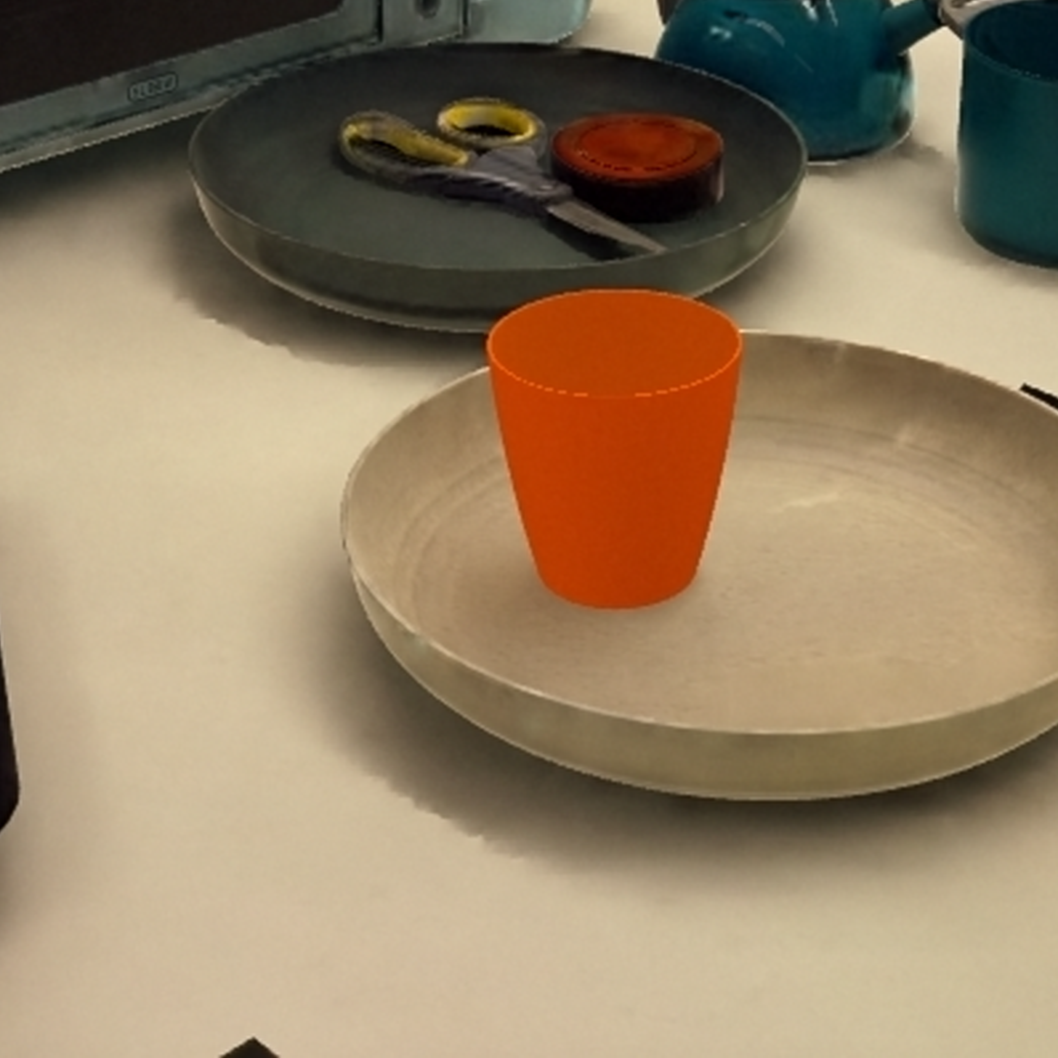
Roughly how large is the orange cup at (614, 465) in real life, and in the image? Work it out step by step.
Physical size: about 10.1 cm
Endpoints: (614, 290), (614, 608)
Size in the image = 608 - 290 = 318 px
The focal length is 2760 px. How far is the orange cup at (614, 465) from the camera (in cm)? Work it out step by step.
Depth = focal length * physical size / size in the image = 2760 * 10.1 / 318 = 87.7 cm
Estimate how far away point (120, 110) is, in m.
1.148
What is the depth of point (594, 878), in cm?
73.6
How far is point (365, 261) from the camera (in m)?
1.014
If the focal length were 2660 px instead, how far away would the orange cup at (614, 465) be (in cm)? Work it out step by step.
Depth = focal length * physical size / size in the image = 2660 * 10.1 / 318 = 84.5 cm
